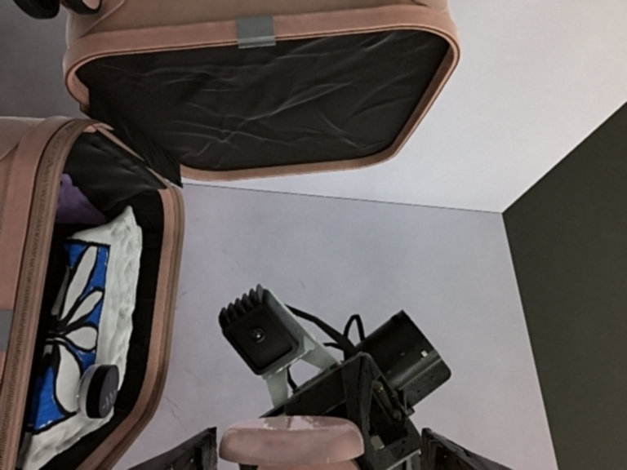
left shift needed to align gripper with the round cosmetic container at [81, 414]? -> Yes
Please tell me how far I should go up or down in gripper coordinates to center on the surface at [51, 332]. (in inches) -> Down 1.5 inches
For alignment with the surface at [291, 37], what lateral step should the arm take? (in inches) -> Left 0.8 inches
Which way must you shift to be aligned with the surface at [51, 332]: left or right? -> Left
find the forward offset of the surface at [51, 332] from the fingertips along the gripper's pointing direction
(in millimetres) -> 220 millimetres
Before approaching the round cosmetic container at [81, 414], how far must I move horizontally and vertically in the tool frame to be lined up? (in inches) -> Left 10.6 inches, down 5.7 inches
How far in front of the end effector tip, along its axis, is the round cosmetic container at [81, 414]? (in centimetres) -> 24.2 centimetres
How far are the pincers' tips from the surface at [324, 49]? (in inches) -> 13.8 inches
